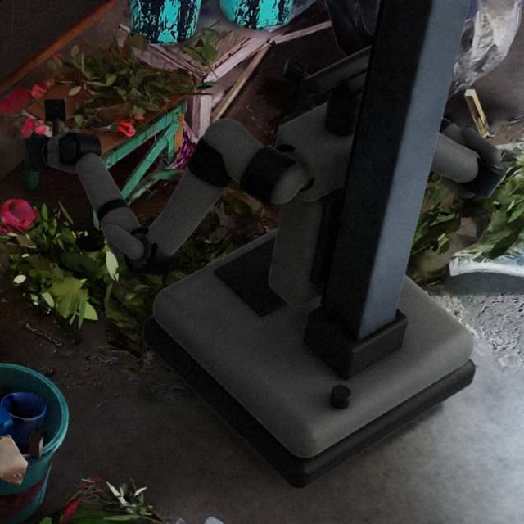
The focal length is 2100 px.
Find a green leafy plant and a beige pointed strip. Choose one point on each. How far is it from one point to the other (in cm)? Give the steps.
Green leafy plant: pixel (71, 276), depth ≈ 435.2 cm
Beige pointed strip: pixel (12, 463), depth ≈ 377.0 cm
Difference across the image ≈ 34.3 cm
Depth difference = 435.2 - 377.0 = 58.2 cm
Straight-line distance = √(difference across the image² + depth difference²) = √(34.3² + 58.2²) = 67.6 cm
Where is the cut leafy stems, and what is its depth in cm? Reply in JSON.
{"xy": [156, 89], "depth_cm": 444.2}
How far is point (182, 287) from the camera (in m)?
4.147
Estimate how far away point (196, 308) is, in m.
4.110
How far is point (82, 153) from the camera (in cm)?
402.3
